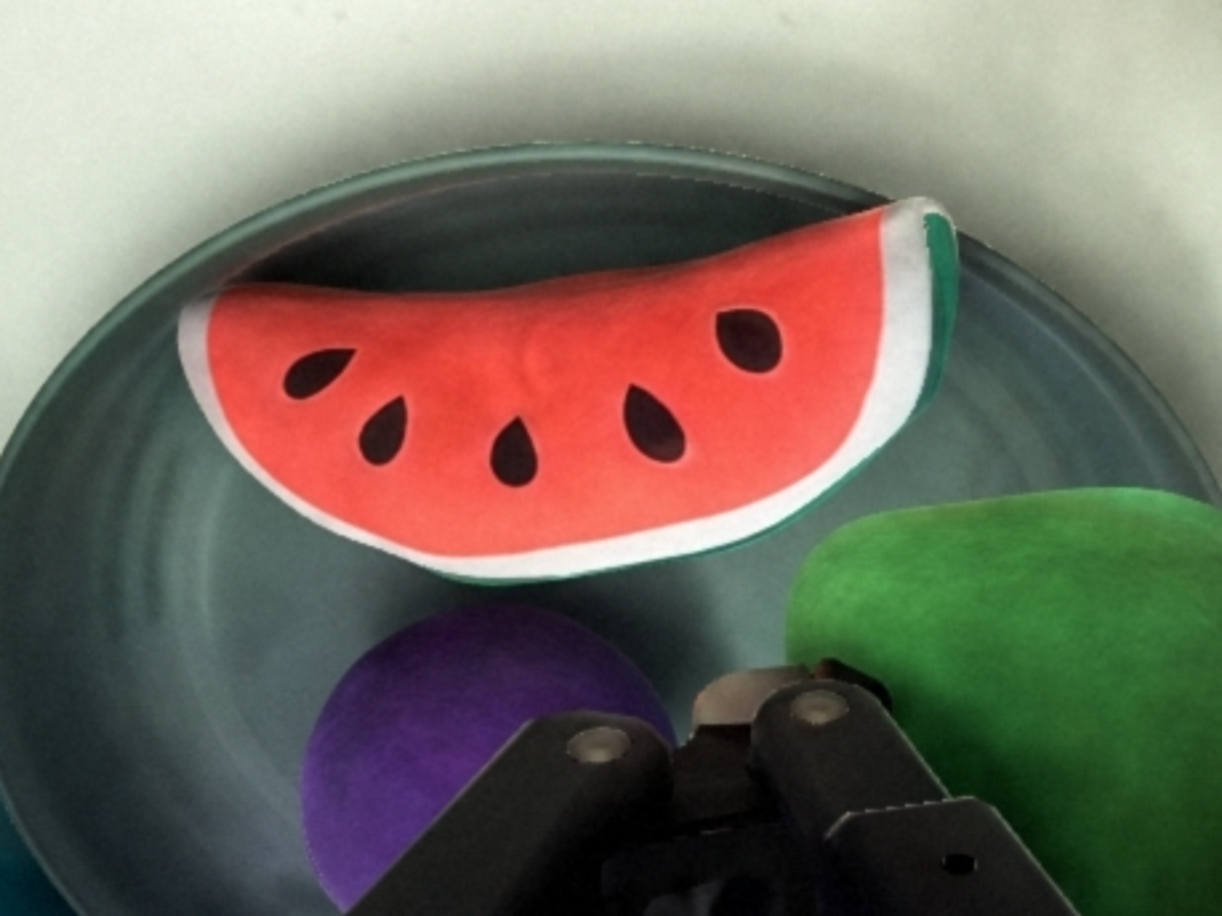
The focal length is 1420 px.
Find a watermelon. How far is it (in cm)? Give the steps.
Pixel: (379, 400)
Edges: (232, 453), (944, 362)
Size in pixels = √((944 - 232)² + (453 - 362)²) = 718 px
Physical size ≈ 12.1 cm
Depth = focal length × physical size / size in pixels = 1420 × 12.1 / 718 = 23.9 cm
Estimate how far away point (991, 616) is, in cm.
12.7
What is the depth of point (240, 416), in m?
0.237
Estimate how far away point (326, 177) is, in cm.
26.5
